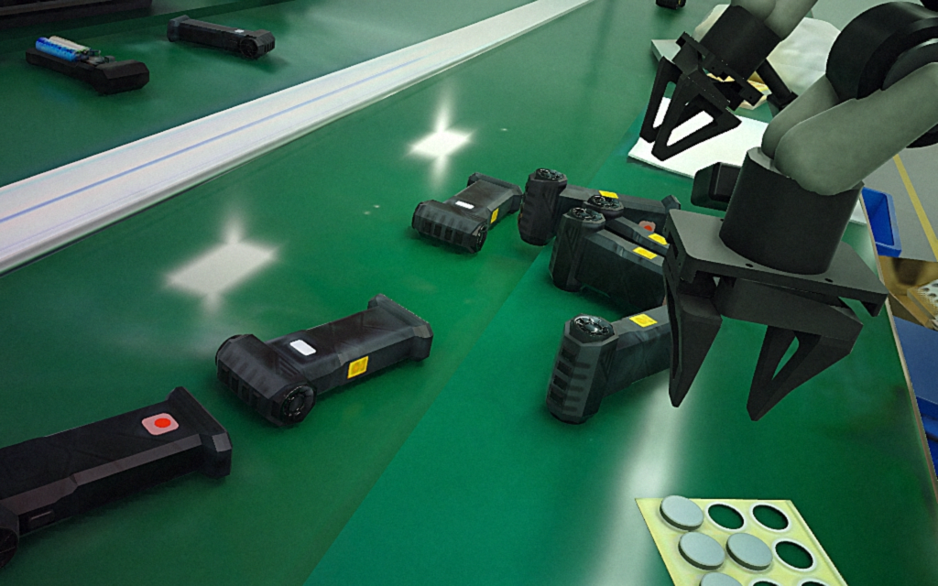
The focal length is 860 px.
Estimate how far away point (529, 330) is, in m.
0.71
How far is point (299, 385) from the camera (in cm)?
55.3
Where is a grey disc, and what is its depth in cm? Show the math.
Pixel: (686, 512)
Edge pixels: (661, 502), (702, 523)
Apparent size = √((702 - 661)² + (523 - 502)²) = 46 px
Physical size ≈ 2.7 cm
Depth = focal length · physical size / apparent size = 860 · 2.7 / 46 = 50.5 cm
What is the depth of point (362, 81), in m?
1.30
